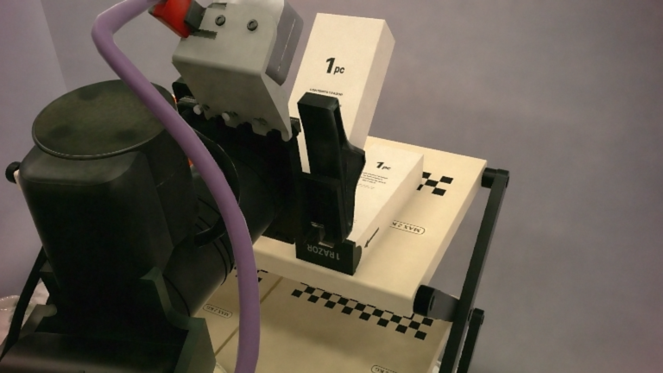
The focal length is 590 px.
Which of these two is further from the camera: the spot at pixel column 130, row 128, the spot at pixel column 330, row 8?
The spot at pixel column 330, row 8, by depth.

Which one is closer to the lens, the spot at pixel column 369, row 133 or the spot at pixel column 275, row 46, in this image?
I'd say the spot at pixel column 275, row 46.

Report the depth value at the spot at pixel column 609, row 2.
That's 61.5 cm.

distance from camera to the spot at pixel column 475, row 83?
I'd estimate 72.9 cm.

